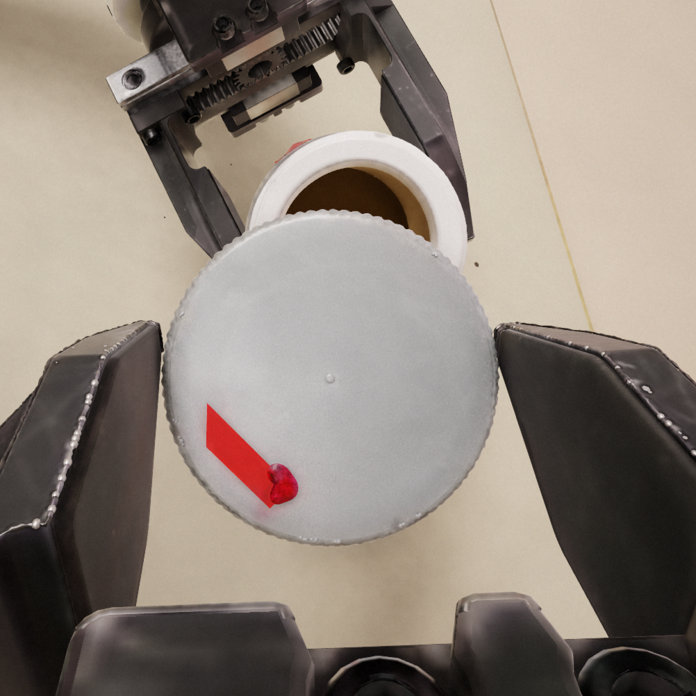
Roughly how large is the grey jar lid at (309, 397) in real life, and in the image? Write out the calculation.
Actual size ≈ 4.9 cm
Edge pixels: (211, 496), (449, 258)
Size in the image = √((449 − 211)² + (496 − 258)²) = 337 px
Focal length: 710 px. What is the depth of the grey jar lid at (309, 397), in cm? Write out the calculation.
Depth = focal length × actual size / size in the image = 710 × 4.9 / 337 = 10.3 cm
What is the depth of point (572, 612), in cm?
26.4
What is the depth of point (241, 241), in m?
0.105
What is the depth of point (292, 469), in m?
0.103
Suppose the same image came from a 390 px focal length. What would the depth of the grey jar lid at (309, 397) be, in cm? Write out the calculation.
Depth = focal length × actual size / size in the image = 390 × 4.9 / 337 = 5.7 cm
